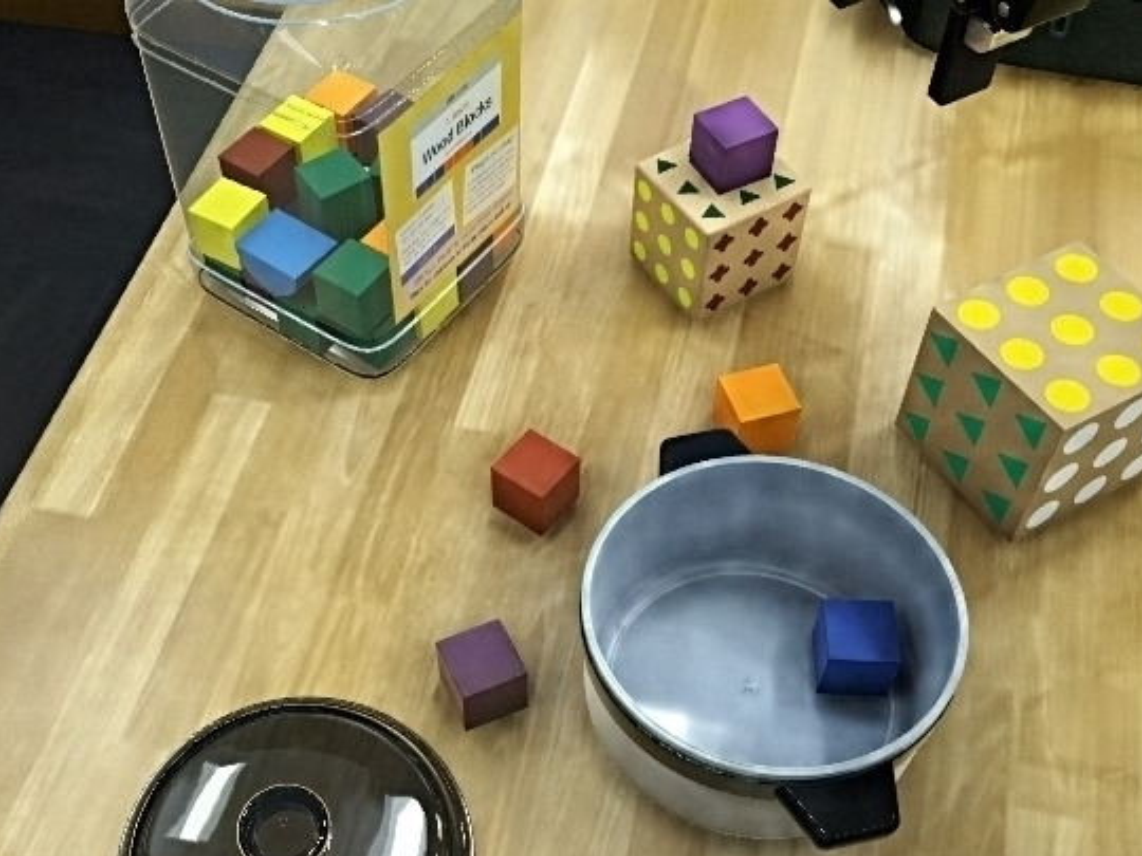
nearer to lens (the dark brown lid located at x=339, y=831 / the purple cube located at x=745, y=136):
The dark brown lid
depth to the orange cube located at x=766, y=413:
55 cm
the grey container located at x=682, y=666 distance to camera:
51 cm
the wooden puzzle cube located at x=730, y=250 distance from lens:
59 cm
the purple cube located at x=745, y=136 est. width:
4 cm
